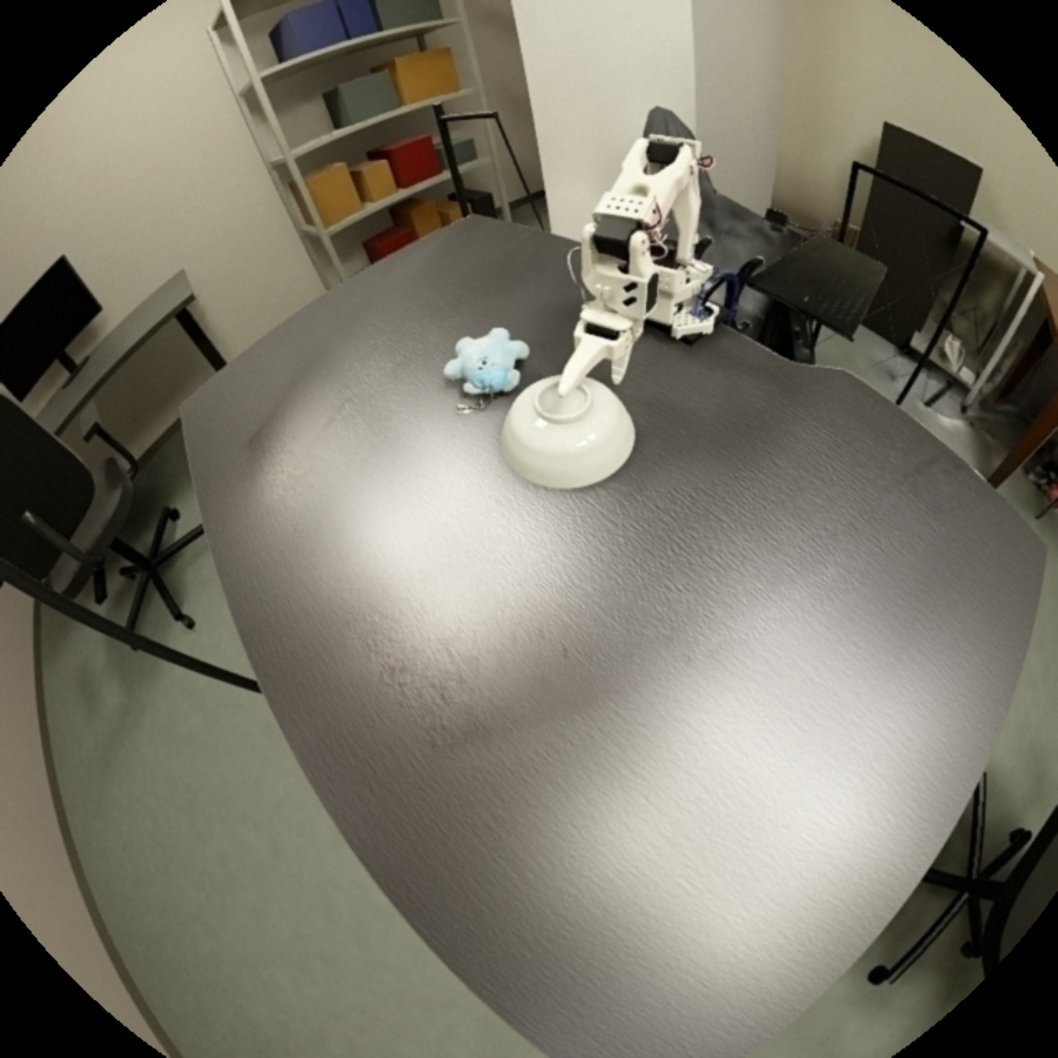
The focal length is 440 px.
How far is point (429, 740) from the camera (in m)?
0.32
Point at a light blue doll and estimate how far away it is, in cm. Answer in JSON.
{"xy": [488, 362], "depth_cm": 45.8}
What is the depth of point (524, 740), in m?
0.31
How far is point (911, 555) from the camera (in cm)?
31.8
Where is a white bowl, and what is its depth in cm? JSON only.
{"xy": [536, 452], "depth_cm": 39.7}
